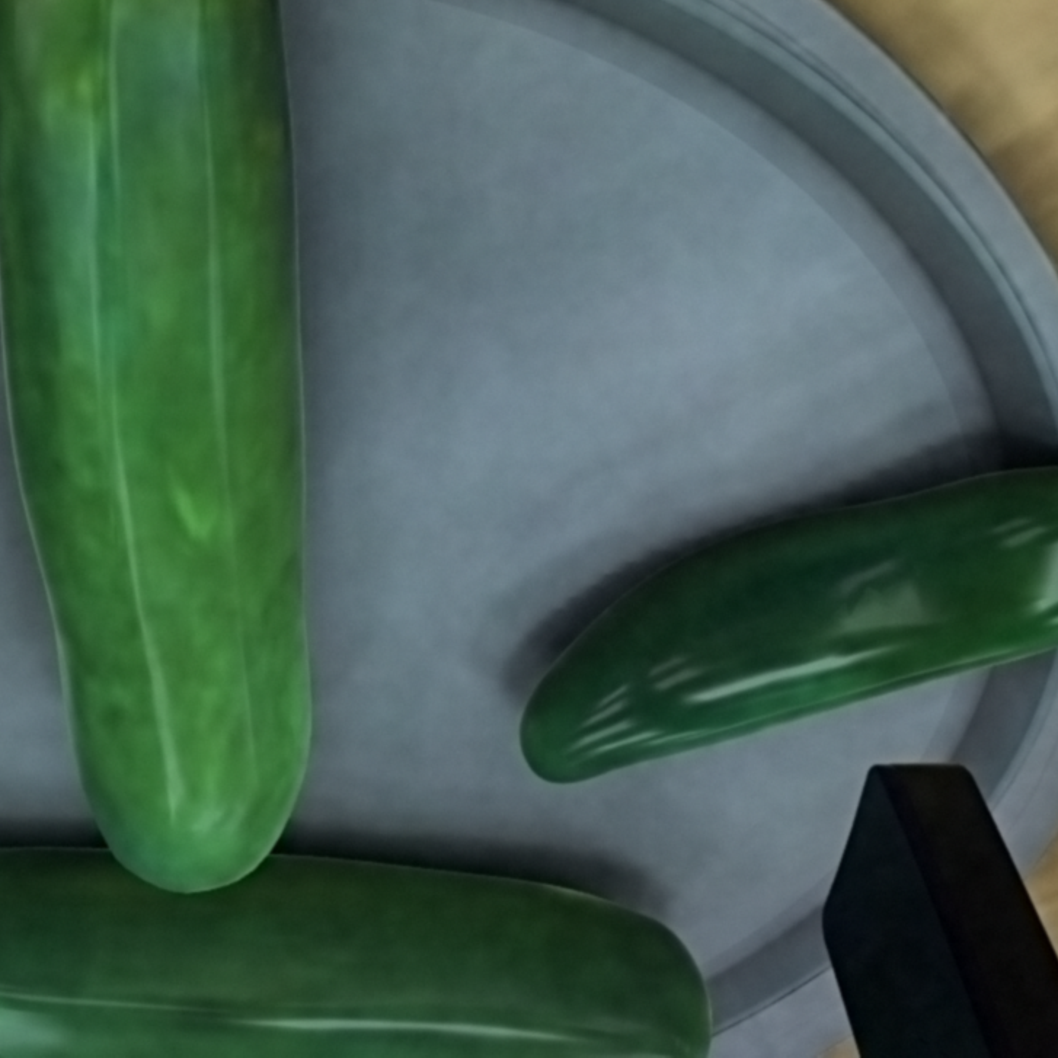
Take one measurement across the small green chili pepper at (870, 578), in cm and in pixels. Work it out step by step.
Actual span ≈ 3.1 cm
Opposite edges: (850, 506), (902, 689)
Span in the image = √((902 - 850)² + (689 - 506)²) = 190 px
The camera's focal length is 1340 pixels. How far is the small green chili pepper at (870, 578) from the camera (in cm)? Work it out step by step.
Distance = focal length · actual span / span in the image = 1340 · 3.1 / 190 = 21.9 cm
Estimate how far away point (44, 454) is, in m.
0.179
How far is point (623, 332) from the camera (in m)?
0.215
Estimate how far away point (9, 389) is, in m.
0.177
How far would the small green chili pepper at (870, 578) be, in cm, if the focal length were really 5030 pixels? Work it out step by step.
Distance = focal length · actual span / span in the image = 5030 · 3.1 / 190 = 82.1 cm
